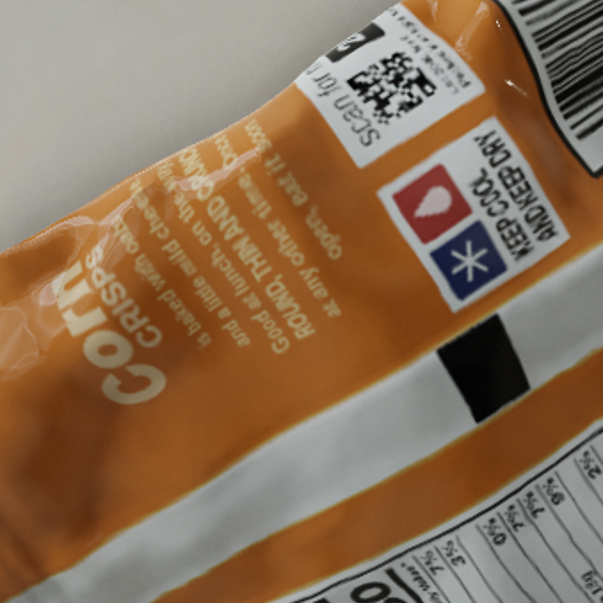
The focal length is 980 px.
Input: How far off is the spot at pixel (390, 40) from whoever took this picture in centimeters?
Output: approximately 13.2 cm
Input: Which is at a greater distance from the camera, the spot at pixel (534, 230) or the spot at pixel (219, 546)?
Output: the spot at pixel (219, 546)
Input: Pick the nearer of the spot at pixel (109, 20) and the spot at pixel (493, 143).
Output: the spot at pixel (493, 143)
